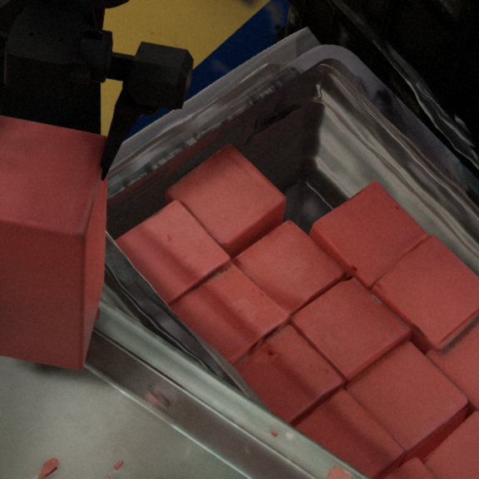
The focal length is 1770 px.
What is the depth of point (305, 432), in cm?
168.4
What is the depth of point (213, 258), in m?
1.76
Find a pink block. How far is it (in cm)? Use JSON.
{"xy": [370, 327], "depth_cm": 175.7}
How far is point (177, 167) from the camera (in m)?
1.79
